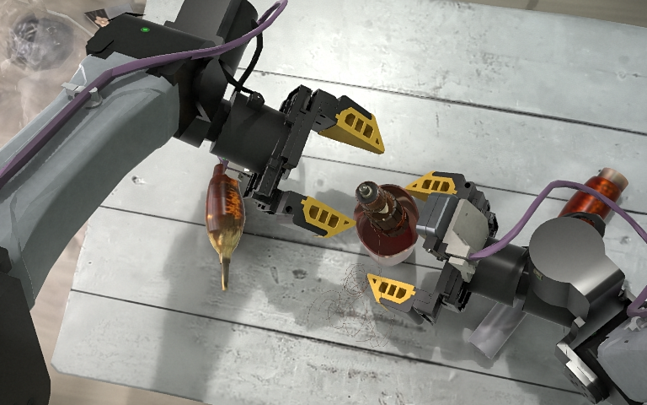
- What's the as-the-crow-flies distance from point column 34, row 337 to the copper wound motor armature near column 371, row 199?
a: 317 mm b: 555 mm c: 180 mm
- a
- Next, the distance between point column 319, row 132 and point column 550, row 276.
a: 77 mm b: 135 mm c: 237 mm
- c
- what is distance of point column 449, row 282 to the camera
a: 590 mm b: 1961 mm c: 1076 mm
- a
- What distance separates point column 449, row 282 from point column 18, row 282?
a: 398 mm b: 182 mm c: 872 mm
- a
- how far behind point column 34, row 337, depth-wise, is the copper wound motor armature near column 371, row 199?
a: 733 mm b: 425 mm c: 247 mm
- c
